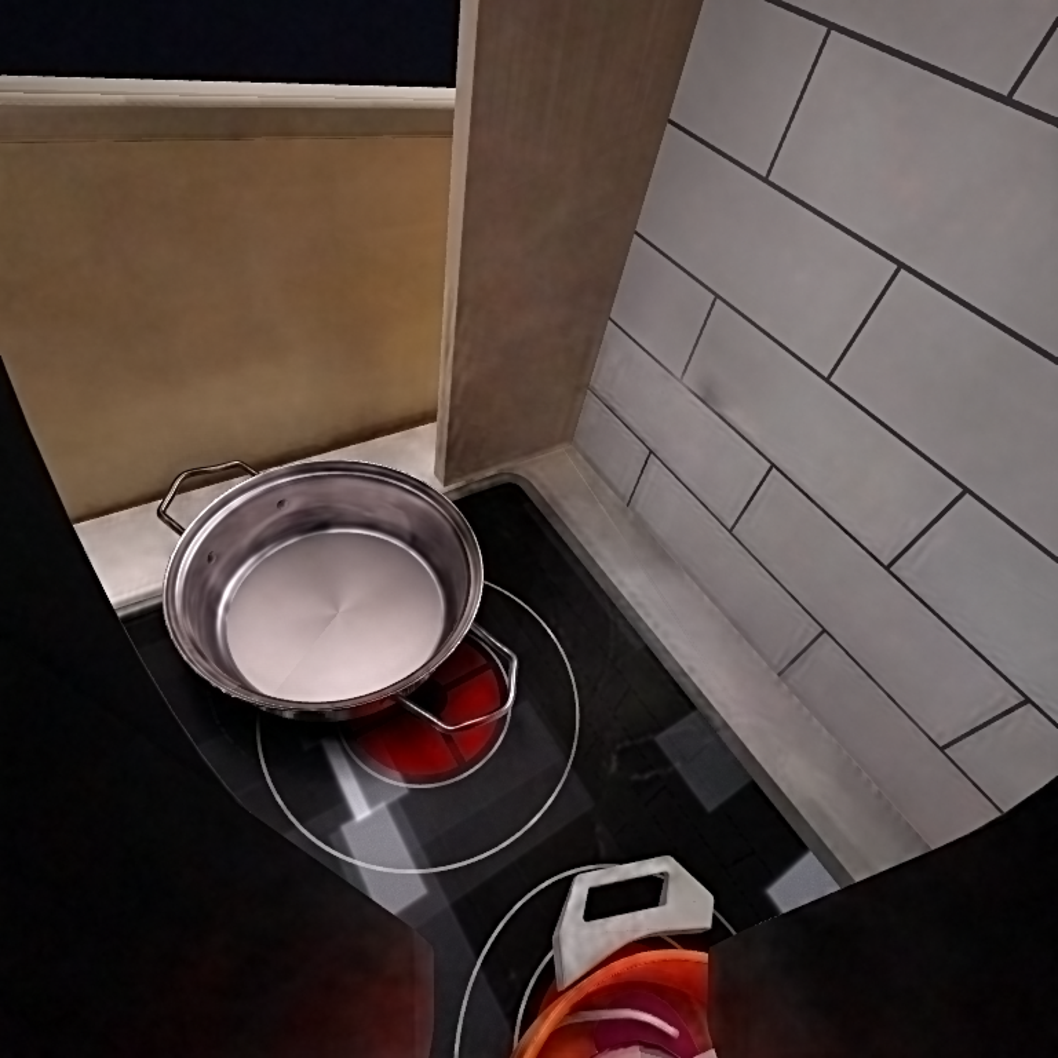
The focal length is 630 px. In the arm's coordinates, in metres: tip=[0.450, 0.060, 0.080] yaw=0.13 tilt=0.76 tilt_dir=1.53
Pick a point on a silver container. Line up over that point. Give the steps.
Silver container: pixel (367, 548)
Spot straight below the gripper: (489, 1013)
Gap right in the image ≈ -0.053 m
Gap up in the image ≈ 0.142 m
Image right, in the arm's axes = (cos(yaw), sin(yaw)) = (cos(0.13), sin(0.13)) = (0.992, 0.130)
Image up, in the arm's axes = (-sin(yaw), cos(yaw)) = (-0.130, 0.992)
Move = gap right × image right + gap up × image up = -0.053 × (0.992, 0.130) + 0.142 × (-0.130, 0.992) = (-0.071, 0.134) m
New position = tip + move = (0.450, 0.060) + (-0.071, 0.134) = (0.379, 0.194) m
Length of the move = √((-0.071)² + 0.134²) = 0.152 m
Already lined up (within 0.02 m)? 0.152 ≥ 0.02, so no
